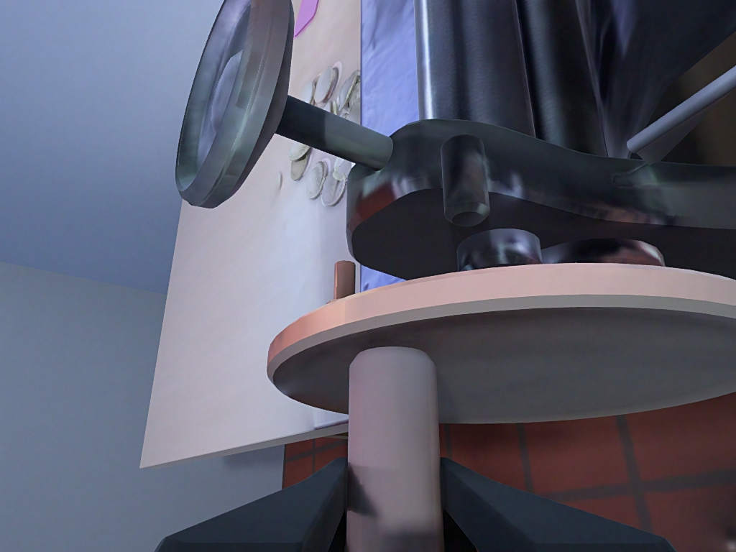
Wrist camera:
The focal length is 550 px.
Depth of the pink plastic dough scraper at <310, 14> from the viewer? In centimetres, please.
Approximately 81.0 cm.
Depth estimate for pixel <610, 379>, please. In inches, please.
Approximately 7.1 in.
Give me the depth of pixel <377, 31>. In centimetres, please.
Approximately 38.3 cm.
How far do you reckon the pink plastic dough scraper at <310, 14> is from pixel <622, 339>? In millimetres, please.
Approximately 793 mm.
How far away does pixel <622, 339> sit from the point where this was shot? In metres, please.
Approximately 0.141 m.
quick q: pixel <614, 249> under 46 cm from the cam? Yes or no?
Yes.
